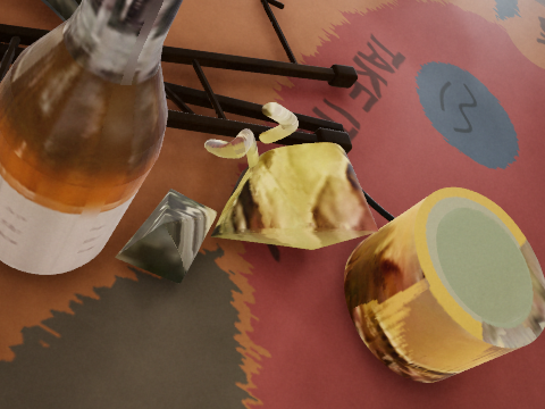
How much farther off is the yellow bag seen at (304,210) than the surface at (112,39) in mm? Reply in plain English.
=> I'd say 104 millimeters.
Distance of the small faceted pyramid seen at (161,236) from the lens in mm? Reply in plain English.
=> It's 214 millimeters away.
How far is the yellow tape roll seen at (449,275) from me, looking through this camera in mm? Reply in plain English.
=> It's 303 millimeters away.
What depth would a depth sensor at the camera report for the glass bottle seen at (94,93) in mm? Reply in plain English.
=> That's 151 millimeters.
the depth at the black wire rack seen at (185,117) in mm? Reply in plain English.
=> I'd estimate 256 millimeters.
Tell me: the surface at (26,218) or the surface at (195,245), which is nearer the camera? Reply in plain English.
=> The surface at (26,218) is nearer.
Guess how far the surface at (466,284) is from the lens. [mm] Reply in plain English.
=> Looks like 296 millimeters.
